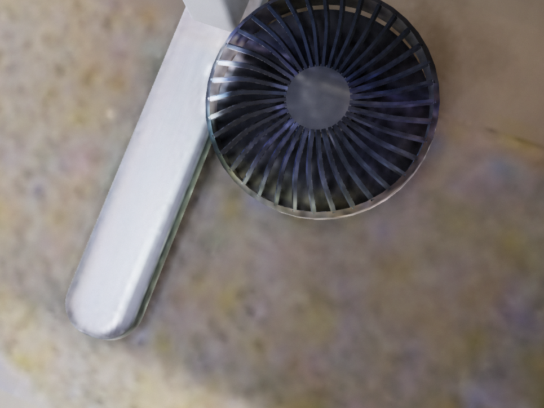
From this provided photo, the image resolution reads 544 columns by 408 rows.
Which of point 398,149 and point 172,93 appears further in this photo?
point 172,93

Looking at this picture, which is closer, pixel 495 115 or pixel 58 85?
pixel 495 115

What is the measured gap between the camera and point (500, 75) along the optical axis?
29.47 inches

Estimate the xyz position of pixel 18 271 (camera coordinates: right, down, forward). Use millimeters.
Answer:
(-250, 66, 765)

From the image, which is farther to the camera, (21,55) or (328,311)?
(21,55)

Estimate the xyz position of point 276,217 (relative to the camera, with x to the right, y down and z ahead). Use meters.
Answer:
(0.004, 0.013, 0.745)

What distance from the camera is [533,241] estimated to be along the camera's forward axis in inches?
27.99

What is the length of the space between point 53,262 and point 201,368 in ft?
0.594

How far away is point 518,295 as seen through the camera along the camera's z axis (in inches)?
27.64

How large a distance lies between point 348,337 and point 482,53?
0.304 m

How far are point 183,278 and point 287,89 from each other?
8.16 inches

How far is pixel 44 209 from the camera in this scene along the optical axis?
2.544ft

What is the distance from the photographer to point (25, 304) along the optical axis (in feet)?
2.482

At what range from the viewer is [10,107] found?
0.804m

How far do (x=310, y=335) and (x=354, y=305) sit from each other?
49 millimetres

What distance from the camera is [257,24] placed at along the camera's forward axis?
717 mm

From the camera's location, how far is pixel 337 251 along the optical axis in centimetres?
73.1
